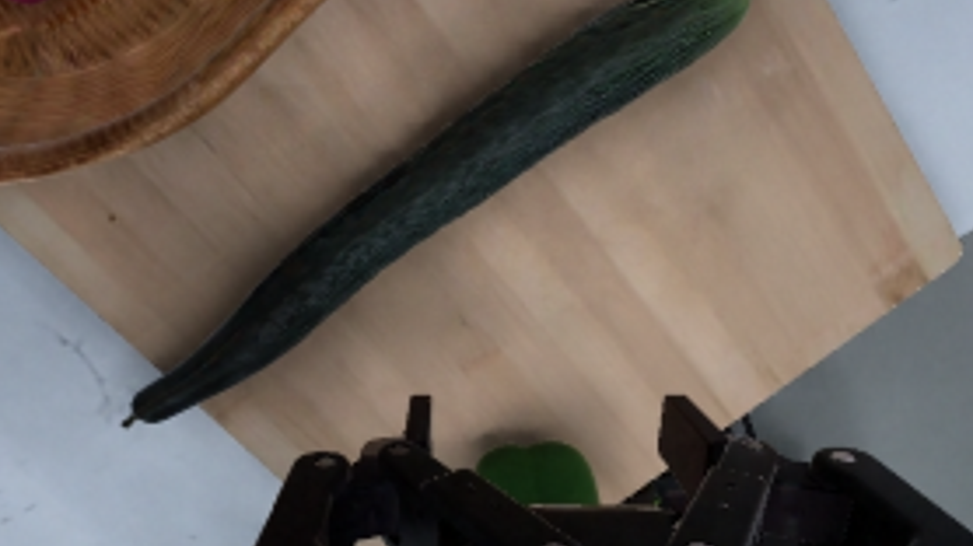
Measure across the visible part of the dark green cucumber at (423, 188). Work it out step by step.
Real size: about 3.2 cm
Opposite edges: (404, 161), (448, 223)
Apparent size = sqrt((448 - 404)^2 + (223 - 161)^2) = 76 px
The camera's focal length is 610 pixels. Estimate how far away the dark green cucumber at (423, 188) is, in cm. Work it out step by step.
Distance from the camera = focal length * real size / apparent size = 610 * 3.2 / 76 = 25.7 cm
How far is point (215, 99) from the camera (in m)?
0.21
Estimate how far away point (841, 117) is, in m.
0.29
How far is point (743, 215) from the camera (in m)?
0.30
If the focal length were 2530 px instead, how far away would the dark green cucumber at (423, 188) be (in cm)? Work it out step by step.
Distance from the camera = focal length * real size / apparent size = 2530 * 3.2 / 76 = 106.5 cm
